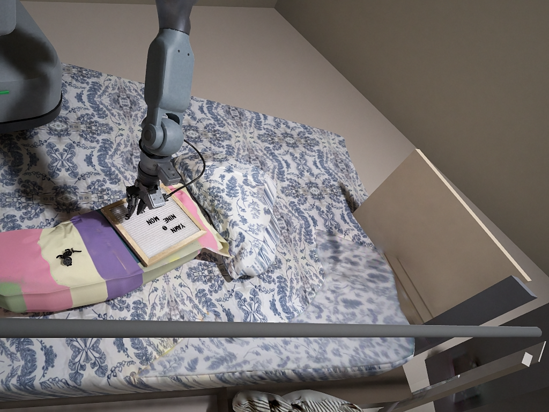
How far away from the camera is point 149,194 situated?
1.046m

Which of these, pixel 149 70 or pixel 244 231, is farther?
pixel 244 231

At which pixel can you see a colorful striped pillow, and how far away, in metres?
(112, 266), 1.083 metres

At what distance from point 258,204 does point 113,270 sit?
0.536 m

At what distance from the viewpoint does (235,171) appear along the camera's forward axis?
4.868 ft

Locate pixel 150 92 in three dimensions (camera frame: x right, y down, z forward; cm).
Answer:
(-29.2, -26.6, 92.7)

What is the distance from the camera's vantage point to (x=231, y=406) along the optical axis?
1220 mm

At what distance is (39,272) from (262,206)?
710 mm

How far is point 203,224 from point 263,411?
61.3 cm

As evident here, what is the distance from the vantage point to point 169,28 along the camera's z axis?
0.909m

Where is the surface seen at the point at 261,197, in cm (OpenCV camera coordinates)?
(-4.8, -3.0, 143.4)

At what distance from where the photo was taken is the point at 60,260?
1.031 metres

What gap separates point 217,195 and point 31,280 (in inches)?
24.59

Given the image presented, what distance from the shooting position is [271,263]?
55.21 inches

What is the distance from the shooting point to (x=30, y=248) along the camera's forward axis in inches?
41.00

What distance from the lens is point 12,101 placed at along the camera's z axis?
1208 millimetres

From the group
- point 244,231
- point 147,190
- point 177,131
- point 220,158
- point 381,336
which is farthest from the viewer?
point 220,158

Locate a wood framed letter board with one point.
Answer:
(140,242)

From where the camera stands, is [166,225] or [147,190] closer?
[147,190]
